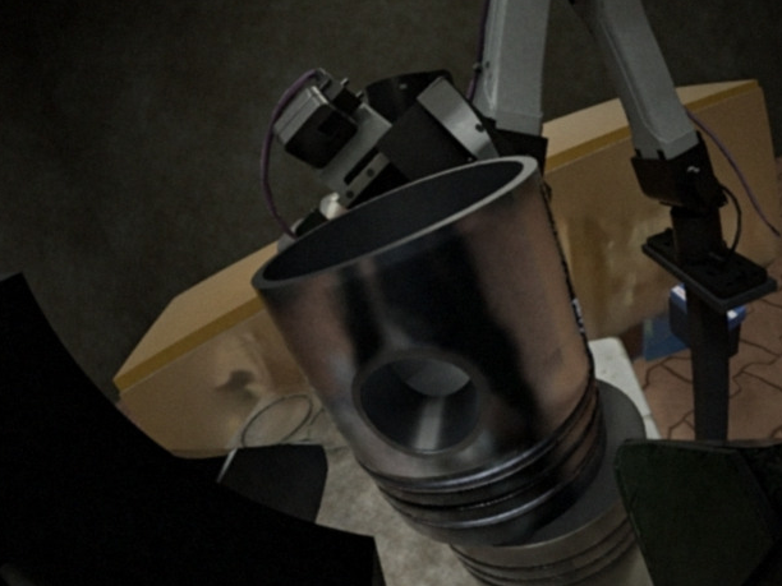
To fit around the silver piston @ (465, 410), the fingers should spread 0.09 m.
From the viewpoint of this photo, the silver piston @ (465, 410) is 0.14 m away.
